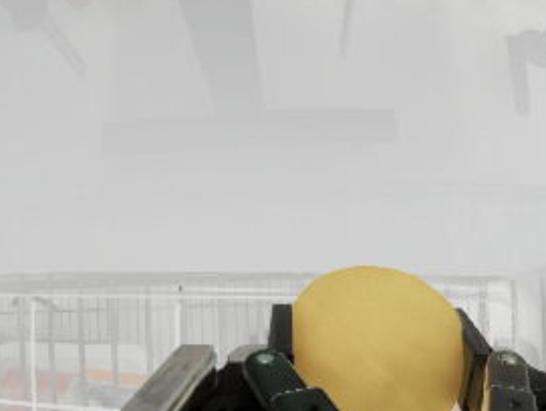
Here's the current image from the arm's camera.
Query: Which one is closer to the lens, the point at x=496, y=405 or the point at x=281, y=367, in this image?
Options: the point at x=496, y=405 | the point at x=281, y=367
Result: the point at x=496, y=405
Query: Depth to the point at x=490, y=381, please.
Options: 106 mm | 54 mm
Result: 106 mm
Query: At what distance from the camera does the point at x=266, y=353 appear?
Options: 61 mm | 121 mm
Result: 121 mm
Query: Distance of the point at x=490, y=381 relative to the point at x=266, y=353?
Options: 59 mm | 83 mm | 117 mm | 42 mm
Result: 59 mm
